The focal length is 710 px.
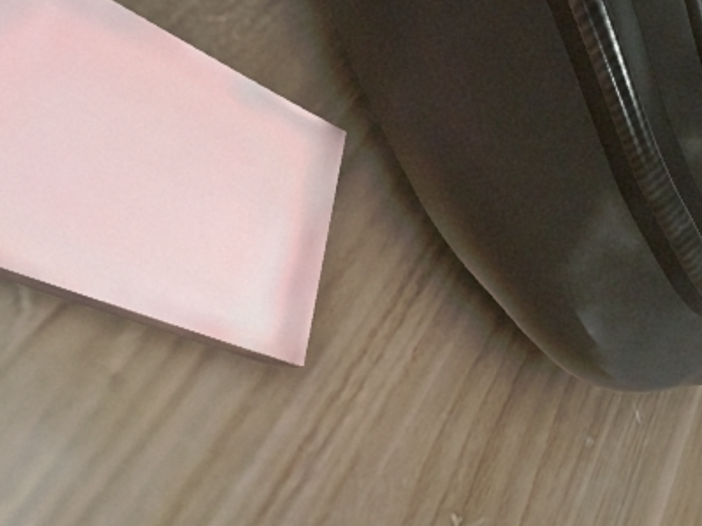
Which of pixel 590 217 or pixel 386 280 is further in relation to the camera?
pixel 386 280

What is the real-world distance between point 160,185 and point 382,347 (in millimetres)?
71

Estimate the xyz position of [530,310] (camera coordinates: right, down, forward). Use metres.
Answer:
(0.040, 0.011, 0.160)

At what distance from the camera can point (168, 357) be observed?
14.6 centimetres

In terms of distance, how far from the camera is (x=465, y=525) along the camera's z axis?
7.33 inches

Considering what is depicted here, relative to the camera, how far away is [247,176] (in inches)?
6.16

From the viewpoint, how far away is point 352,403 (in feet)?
0.564

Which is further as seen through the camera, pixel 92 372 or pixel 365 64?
pixel 365 64

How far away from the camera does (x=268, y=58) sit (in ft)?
0.582

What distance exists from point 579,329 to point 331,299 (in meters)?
0.058

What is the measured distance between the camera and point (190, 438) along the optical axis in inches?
5.71

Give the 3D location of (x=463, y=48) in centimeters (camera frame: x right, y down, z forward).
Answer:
(2.1, -4.1, 13.7)

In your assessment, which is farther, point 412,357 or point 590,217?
point 412,357

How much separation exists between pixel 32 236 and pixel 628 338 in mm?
126

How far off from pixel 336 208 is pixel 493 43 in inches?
2.47

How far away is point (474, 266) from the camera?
0.171m

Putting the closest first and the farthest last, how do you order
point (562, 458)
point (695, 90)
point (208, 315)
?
point (695, 90)
point (208, 315)
point (562, 458)

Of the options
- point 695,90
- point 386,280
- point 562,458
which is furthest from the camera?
point 562,458

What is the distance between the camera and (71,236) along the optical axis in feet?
0.428

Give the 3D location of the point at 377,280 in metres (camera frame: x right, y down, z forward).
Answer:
(0.007, 0.005, 0.185)

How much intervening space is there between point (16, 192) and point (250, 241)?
0.157 ft

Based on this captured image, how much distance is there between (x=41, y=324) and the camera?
132 millimetres

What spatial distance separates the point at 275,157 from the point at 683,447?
19.0cm
